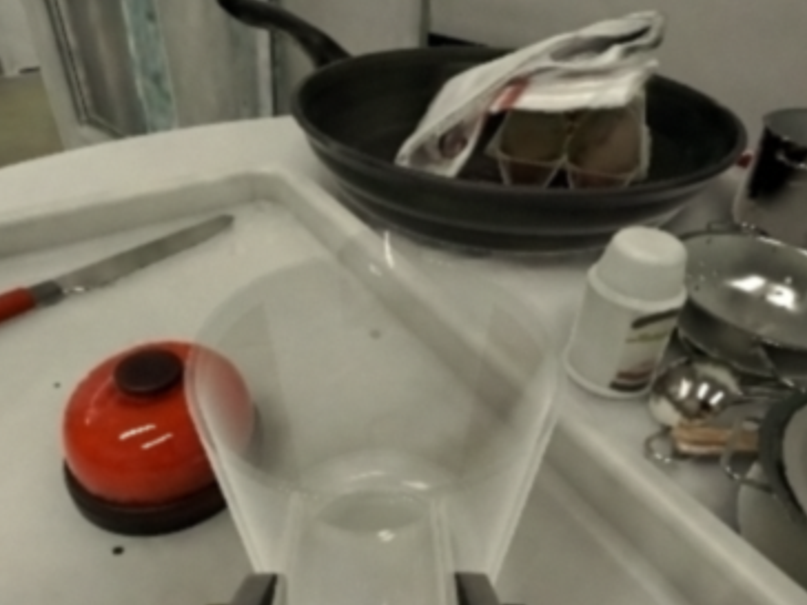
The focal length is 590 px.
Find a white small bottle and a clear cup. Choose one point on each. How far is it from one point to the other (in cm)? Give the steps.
White small bottle: pixel (615, 324), depth ≈ 24.4 cm
Clear cup: pixel (353, 446), depth ≈ 19.9 cm
Gap in the image plane ≈ 11.3 cm
Depth gap = 24.4 - 19.9 = 4.5 cm
Straight-line distance = √(gap in the image plane² + depth gap²) = √(11.3² + 4.5²) = 12.2 cm
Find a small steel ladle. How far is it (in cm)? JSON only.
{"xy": [692, 400], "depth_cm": 23.8}
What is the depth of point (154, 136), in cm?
50.7
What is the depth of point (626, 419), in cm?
25.6
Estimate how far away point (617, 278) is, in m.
0.239
